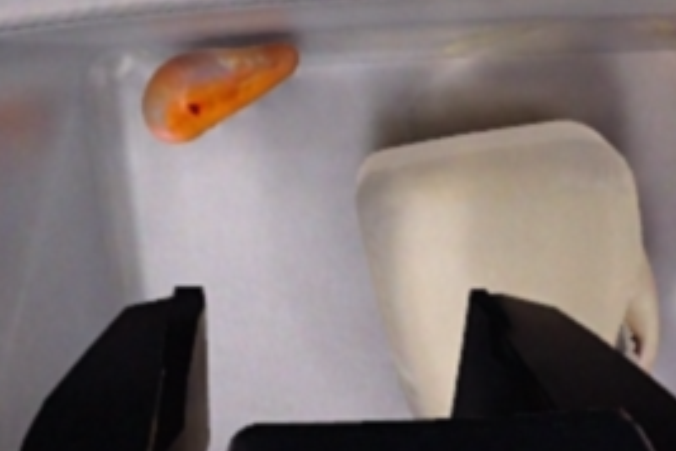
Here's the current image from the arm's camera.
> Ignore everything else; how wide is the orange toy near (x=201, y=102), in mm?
roughly 16 mm
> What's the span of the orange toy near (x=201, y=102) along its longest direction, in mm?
31 mm end to end.
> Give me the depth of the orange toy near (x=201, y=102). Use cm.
Estimated at 17.6 cm.
